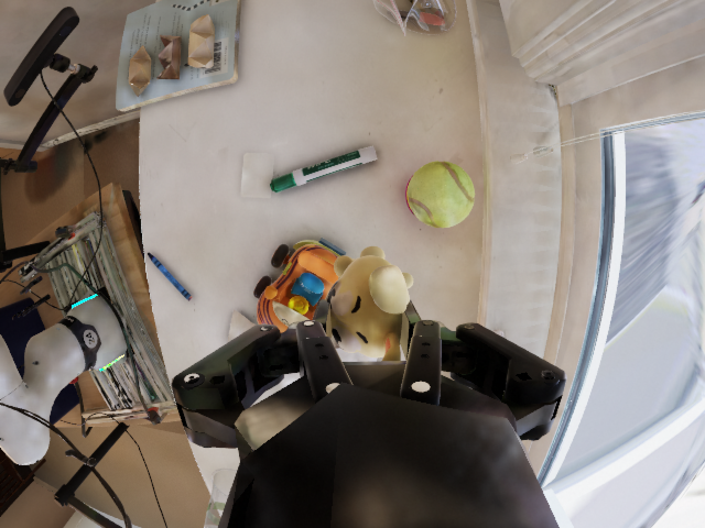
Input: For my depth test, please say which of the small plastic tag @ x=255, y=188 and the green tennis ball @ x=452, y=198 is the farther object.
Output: small plastic tag
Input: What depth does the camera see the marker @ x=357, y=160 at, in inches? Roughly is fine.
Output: 13
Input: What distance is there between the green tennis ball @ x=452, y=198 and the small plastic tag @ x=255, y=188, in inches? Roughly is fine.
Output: 9
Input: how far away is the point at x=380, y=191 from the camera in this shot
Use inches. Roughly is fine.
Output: 14
